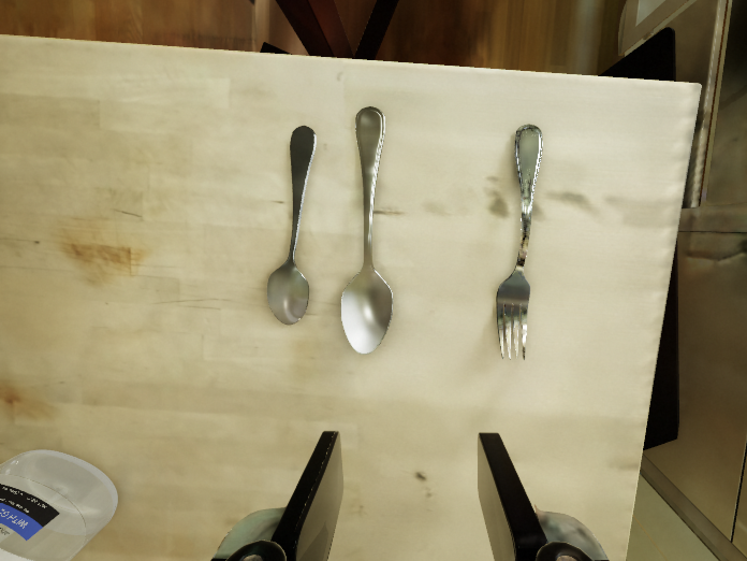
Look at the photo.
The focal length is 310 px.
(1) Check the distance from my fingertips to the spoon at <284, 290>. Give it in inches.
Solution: 7 inches.
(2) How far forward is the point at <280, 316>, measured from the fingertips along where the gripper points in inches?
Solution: 6 inches.
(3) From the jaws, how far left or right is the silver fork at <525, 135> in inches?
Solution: 3 inches to the right.
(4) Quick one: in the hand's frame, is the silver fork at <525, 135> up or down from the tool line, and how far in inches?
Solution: 6 inches up.
